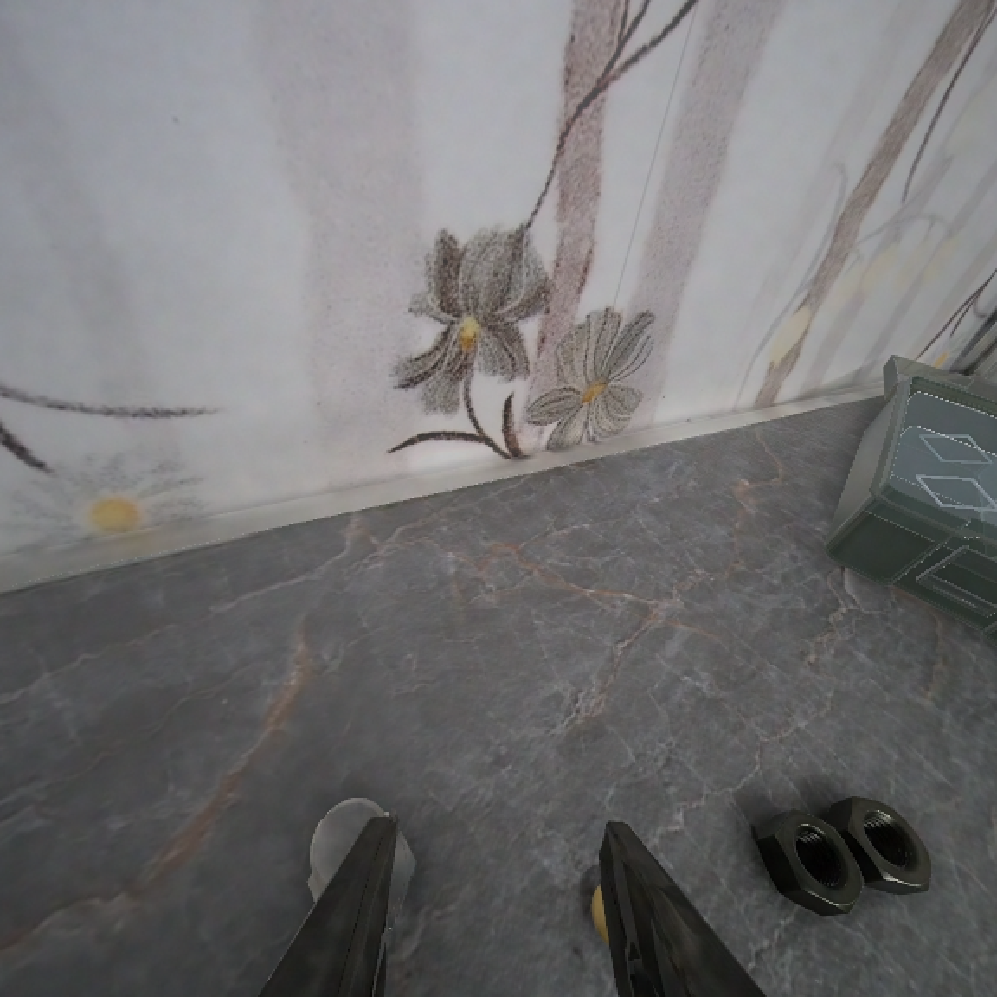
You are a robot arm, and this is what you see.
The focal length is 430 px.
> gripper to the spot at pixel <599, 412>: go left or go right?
right
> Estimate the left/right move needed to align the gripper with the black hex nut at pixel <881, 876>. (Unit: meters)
0.111 m right
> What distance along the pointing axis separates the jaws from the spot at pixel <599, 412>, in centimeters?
26.4 cm
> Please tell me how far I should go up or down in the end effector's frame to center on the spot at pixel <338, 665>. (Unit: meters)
0.017 m down
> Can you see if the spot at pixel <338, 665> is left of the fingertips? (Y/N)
Y
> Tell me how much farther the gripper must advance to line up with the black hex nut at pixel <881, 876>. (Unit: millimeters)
35 mm
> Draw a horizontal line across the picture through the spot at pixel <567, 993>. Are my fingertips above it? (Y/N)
Y
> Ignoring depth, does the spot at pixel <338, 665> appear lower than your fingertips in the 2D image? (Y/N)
N
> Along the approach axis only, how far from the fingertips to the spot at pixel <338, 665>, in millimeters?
83 mm
